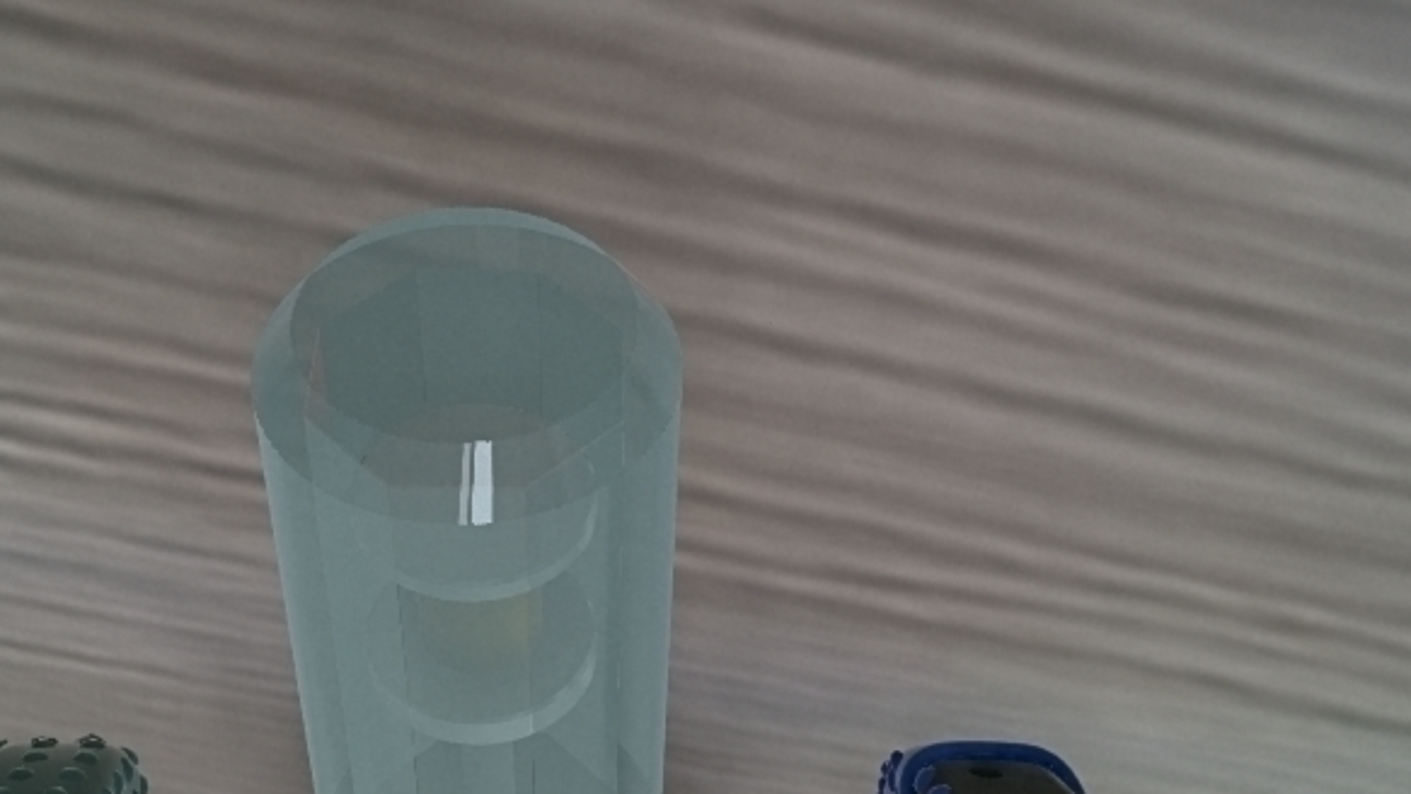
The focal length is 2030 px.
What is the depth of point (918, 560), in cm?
16.4
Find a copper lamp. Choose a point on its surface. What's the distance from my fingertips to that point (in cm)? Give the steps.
Where the fingertips would meet: at (514, 779), depth: about 13.4 cm
Copper lamp: at (458, 446), depth: about 12.0 cm
Ahead = object depth - fingertip depth = 12.0 - 13.4 = -1.4 cm
Right of the fingertips: about -0.3 cm
Down from the fingertips: about -2.2 cm
Straight-line distance = sqrt(ahead^2 + right^2 + down^2) = sqrt((-1.4)^2 + (-0.3)^2 + (-2.2)^2) = 2.6 cm
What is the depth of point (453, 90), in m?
0.13
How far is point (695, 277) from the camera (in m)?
0.14
